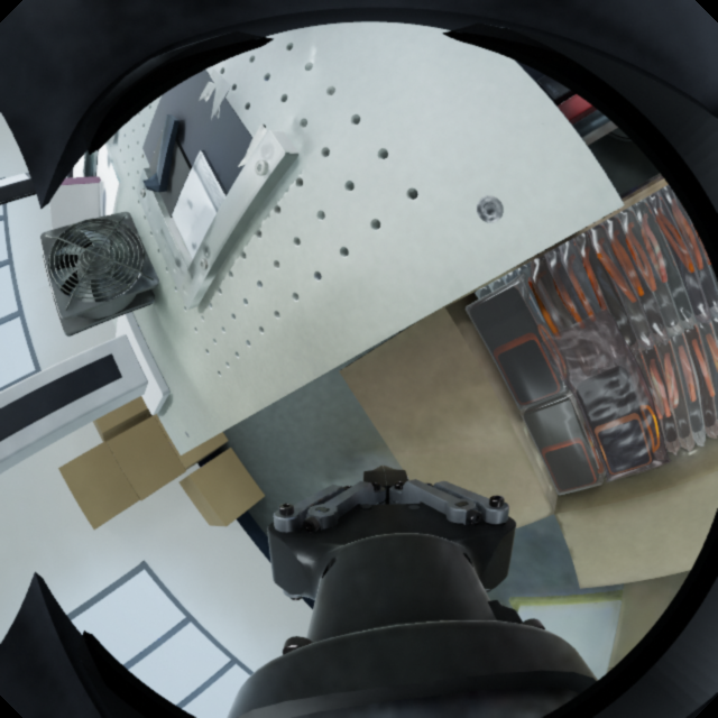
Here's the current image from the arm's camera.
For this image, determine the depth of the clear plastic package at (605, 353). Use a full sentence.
Along the camera's viewing axis, the clear plastic package at (605, 353) is 298 mm out.

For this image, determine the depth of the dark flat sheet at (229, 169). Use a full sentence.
Along the camera's viewing axis, the dark flat sheet at (229, 169) is 199 mm out.

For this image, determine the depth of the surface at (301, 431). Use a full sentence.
Along the camera's viewing axis, the surface at (301, 431) is 1689 mm out.

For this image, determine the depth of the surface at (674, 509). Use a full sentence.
Along the camera's viewing axis, the surface at (674, 509) is 255 mm out.

